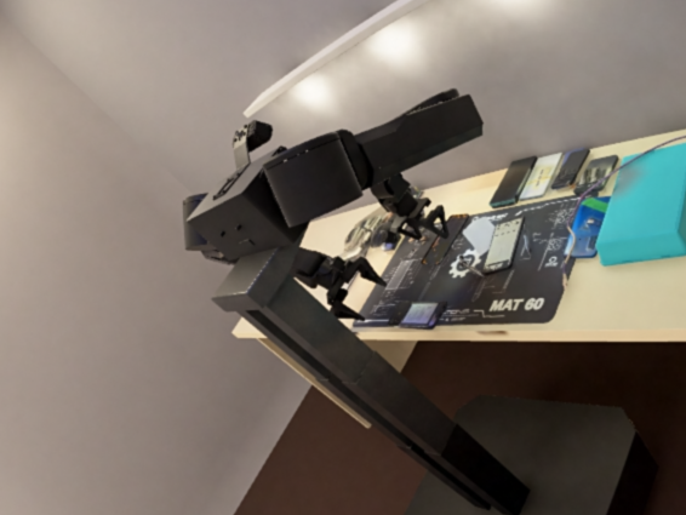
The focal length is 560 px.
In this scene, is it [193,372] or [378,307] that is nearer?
[378,307]

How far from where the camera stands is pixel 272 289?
0.901 m

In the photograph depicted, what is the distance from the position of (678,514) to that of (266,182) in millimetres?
1261

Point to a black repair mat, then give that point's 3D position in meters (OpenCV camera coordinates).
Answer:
[538, 282], at (0.374, 0.044, 1.024)

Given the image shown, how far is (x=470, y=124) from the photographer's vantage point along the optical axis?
1.005 m

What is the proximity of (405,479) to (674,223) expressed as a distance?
4.764 ft

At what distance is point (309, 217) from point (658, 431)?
4.001 ft

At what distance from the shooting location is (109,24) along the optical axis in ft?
5.902

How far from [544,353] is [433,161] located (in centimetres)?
83.1

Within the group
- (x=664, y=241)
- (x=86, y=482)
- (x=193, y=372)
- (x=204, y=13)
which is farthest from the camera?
(x=193, y=372)

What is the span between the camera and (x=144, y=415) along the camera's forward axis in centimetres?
233.0

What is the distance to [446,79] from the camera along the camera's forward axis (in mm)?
1300

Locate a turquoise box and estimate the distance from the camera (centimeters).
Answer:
(641,216), 87.5 centimeters

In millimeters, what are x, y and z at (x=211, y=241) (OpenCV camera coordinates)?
(-251, -33, 1051)

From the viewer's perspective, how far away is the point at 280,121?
1.788m

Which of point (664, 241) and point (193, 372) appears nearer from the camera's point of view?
point (664, 241)

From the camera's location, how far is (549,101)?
118.1cm

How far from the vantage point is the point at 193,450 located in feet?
7.998

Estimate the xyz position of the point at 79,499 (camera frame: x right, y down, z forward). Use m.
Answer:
(-1.171, 1.024, 2.094)
